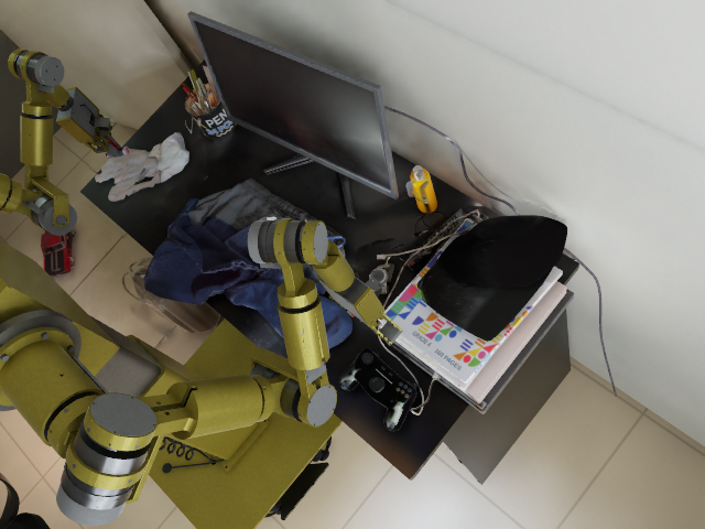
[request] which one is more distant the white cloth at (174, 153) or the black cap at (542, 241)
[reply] the white cloth
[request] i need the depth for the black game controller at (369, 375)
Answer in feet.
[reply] 4.8 feet
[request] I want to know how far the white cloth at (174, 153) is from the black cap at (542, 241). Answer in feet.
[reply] 3.2 feet
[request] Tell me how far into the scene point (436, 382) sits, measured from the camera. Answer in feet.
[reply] 4.8 feet
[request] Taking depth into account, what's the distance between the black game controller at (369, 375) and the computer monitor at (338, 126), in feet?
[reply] 1.7 feet
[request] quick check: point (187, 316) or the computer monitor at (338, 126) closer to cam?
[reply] the computer monitor at (338, 126)
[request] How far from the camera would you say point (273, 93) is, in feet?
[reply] 5.1 feet
